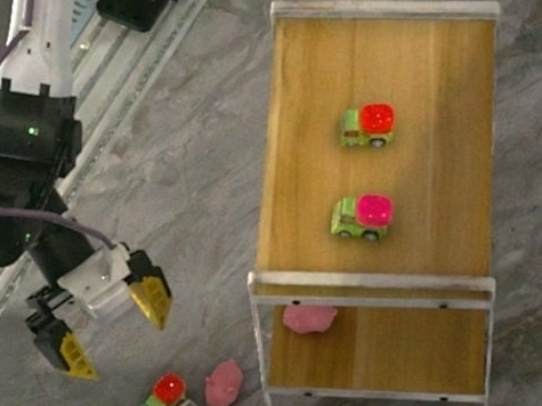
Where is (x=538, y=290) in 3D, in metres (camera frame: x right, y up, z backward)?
(0.272, -0.089, -2.077)

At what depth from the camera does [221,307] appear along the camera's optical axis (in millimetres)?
2095

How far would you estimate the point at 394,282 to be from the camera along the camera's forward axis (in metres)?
1.685

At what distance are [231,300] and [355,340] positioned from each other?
24.9 cm

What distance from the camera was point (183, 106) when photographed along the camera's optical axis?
222.8cm

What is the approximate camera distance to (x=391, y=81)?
1819mm

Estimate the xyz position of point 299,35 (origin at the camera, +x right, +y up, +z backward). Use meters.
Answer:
(0.026, 0.151, -1.853)

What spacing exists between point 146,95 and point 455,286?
65.9 cm

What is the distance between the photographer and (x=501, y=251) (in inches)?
82.82

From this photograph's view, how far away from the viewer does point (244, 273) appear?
6.934ft

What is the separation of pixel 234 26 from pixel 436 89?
1.682ft

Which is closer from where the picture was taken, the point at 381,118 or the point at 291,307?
the point at 381,118

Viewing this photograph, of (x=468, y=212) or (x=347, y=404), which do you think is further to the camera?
(x=347, y=404)

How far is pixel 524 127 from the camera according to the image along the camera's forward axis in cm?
218.0

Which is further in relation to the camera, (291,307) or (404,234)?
(291,307)

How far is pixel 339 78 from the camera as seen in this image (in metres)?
1.825

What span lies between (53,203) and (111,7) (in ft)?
1.365

